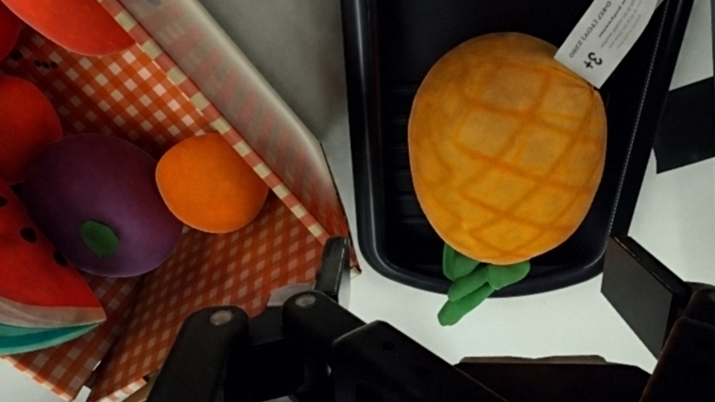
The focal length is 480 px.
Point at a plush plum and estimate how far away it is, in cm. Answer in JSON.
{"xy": [98, 221], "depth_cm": 22.6}
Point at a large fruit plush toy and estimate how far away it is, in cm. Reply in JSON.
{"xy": [527, 96], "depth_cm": 17.2}
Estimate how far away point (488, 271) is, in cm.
24.1
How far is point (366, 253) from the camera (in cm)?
28.3
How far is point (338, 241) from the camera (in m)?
0.150
